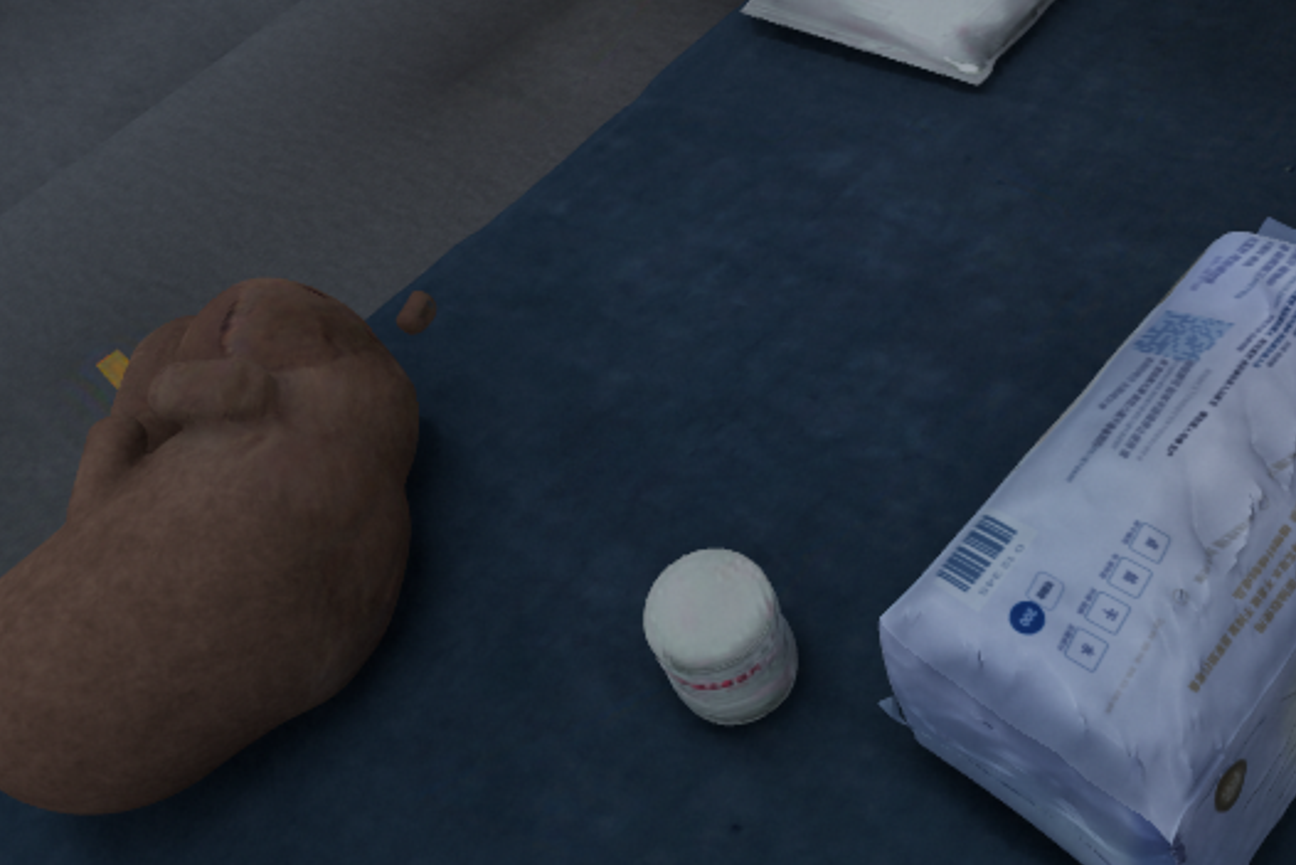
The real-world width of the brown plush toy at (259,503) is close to 13.5 cm.
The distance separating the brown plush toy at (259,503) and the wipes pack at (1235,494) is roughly 35.3 cm.
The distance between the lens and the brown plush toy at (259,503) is 41.8 cm.
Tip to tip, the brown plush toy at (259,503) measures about 23.5 cm.
